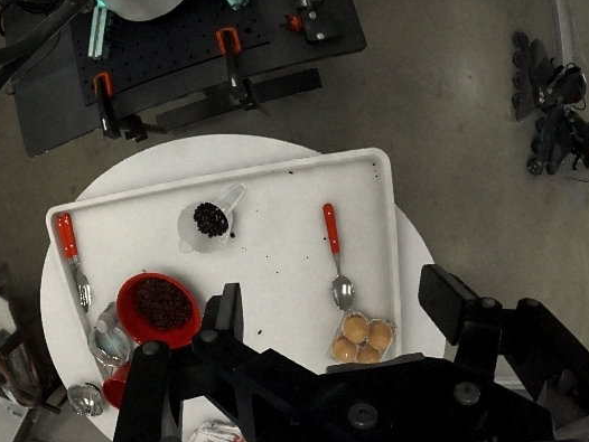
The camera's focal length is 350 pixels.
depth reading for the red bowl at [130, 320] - 59.7 centimetres
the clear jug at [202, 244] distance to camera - 55.5 centimetres
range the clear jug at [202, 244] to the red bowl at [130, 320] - 22.3 centimetres
